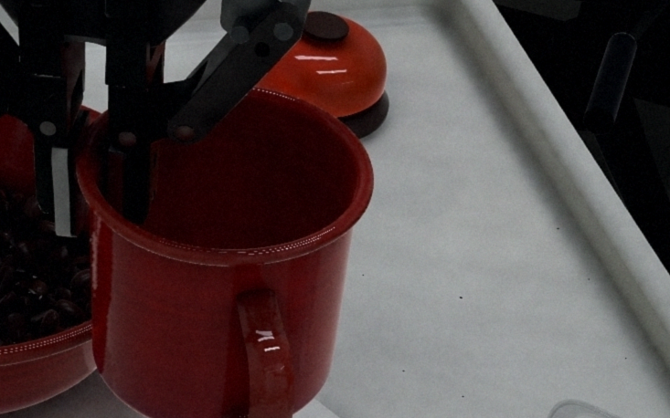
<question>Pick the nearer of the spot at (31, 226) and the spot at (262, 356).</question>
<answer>The spot at (262, 356).</answer>
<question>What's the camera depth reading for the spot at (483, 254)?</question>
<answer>790 millimetres.</answer>
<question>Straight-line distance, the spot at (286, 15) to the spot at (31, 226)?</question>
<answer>246 millimetres.</answer>
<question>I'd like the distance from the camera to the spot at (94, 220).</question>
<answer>565 millimetres.</answer>
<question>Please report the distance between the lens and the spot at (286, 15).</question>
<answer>524 millimetres.</answer>
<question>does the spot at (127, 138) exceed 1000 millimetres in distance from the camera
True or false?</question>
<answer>False.</answer>
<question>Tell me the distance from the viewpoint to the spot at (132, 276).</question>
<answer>556 millimetres.</answer>
